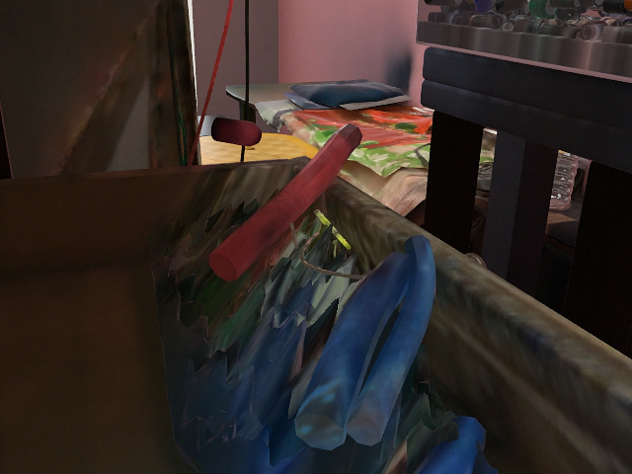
At full length, the dark red knob at 229,131 measures close to 0.026 m.
The dark red knob at 229,131 is approximately 0.012 m in width.
In the real scene, the dark blue bag at 341,93 and the dark red knob at 229,131 are separated by 1.391 m, point to point.
Comparing the dark red knob at 229,131 and the dark blue bag at 341,93, the more distant object is the dark blue bag.
